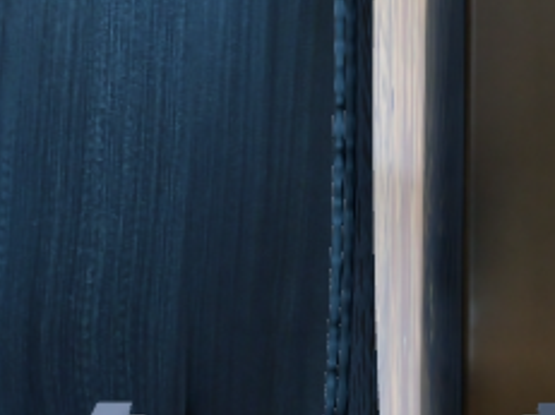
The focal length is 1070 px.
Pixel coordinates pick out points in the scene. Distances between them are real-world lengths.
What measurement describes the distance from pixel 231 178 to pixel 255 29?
70mm

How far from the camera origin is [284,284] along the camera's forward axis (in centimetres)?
48.9

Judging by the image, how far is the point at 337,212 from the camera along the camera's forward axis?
0.140 metres

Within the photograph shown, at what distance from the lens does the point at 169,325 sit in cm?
48.9

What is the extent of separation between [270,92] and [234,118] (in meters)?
0.020

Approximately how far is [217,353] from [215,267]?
0.126 ft

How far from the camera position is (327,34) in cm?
49.7

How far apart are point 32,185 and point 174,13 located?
0.329ft

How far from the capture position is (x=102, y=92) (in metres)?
0.499

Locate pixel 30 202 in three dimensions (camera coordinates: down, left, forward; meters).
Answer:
(-0.002, 0.108, 0.495)

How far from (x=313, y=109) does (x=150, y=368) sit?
0.449 feet

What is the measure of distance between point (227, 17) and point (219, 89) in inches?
1.34

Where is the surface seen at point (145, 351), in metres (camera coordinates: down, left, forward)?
(0.063, 0.058, 0.489)

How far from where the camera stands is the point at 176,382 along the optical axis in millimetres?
487

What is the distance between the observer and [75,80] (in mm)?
499

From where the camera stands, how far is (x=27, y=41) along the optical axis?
0.501m

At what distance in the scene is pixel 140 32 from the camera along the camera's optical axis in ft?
1.642

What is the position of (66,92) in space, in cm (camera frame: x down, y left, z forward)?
(-5.2, 9.4, 49.9)
